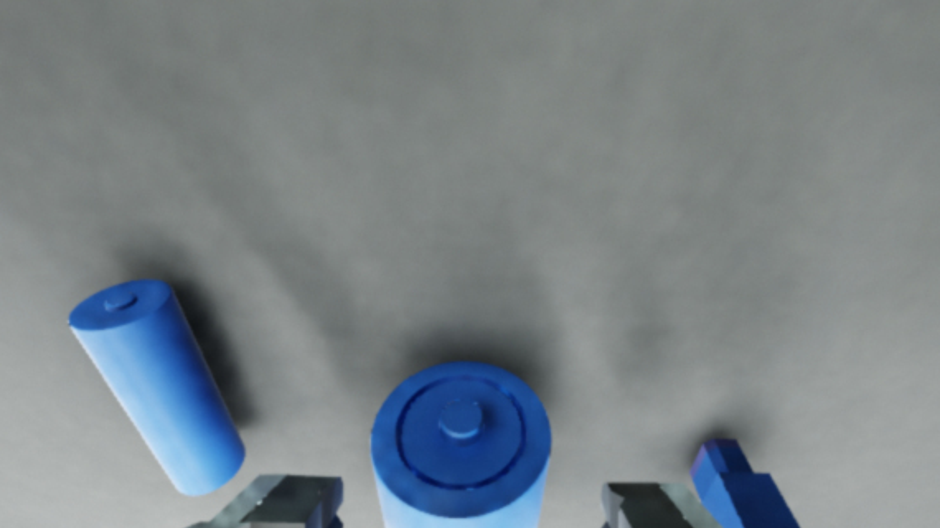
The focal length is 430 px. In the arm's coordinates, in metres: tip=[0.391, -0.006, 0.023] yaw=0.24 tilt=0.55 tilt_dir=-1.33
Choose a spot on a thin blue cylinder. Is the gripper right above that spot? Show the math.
Thin blue cylinder: pixel (202, 447)
Spot straight below the gripper: (475, 412)
Error right in the image ~ -0.058 m
Error up in the image ~ 0.003 m
Image right, in the arm's axes = (cos(yaw), sin(yaw)) = (cos(0.24), sin(0.24)) = (0.971, 0.238)
Image up, in the arm's axes = (-sin(yaw), cos(yaw)) = (-0.238, 0.971)
Move = error right * image right + error up * image up = -0.058 * (0.971, 0.238) + 0.003 * (-0.238, 0.971) = (-0.057, -0.011) m
New position = tip + move = (0.391, -0.006) + (-0.057, -0.011) = (0.334, -0.017) m
Distance to move = sqrt((-0.057)**2 + (-0.011)**2) = 0.058 m
Lined up (within 0.02 m)? 0.058 >= 0.02, so no
